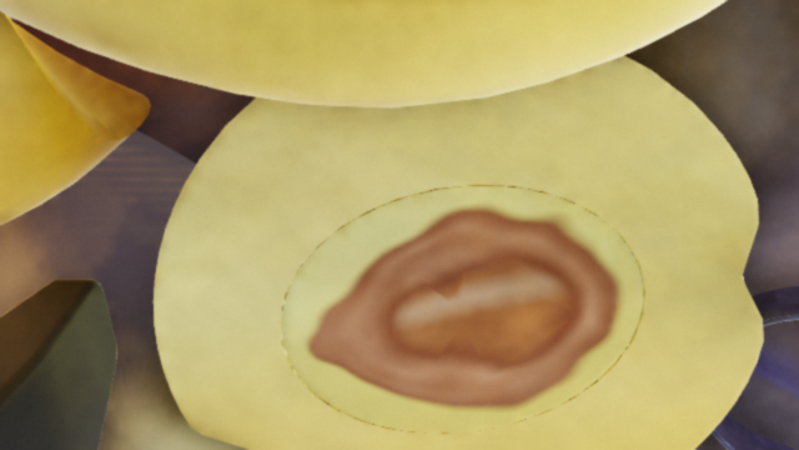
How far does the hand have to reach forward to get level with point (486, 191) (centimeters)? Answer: 0.8
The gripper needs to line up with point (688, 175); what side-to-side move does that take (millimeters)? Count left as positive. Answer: -22
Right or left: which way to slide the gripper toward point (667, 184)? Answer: right
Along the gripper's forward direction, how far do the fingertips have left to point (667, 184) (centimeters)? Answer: 0.8
